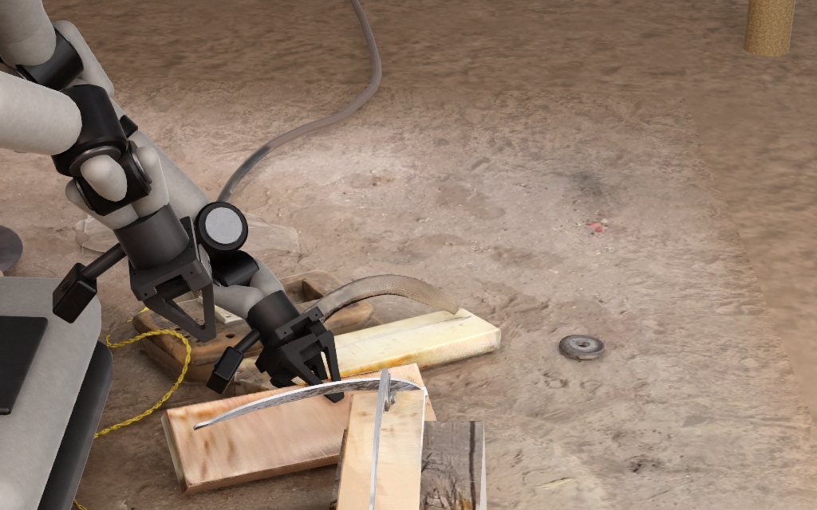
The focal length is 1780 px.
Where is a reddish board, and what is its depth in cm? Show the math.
Pixel: (312, 419)
Endpoints: (270, 389), (287, 473)
Span in pixels = sqrt((287 - 270)^2 + (473 - 389)^2) = 86 px
Actual span: about 9.6 cm
Distance from the camera = focal length * actual span / span in pixels = 1780 * 9.6 / 86 = 198.7 cm
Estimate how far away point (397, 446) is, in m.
1.828
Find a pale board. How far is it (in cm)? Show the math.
Pixel: (384, 443)
Endpoints: (345, 437), (422, 442)
Span in pixels = sqrt((422 - 345)^2 + (442 - 437)^2) = 77 px
Actual span: about 8.0 cm
Distance from the camera = focal length * actual span / span in pixels = 1780 * 8.0 / 77 = 184.9 cm
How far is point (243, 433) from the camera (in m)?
1.982
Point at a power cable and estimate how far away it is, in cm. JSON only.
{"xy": [361, 14], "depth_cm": 353.6}
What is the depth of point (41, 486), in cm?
168.5
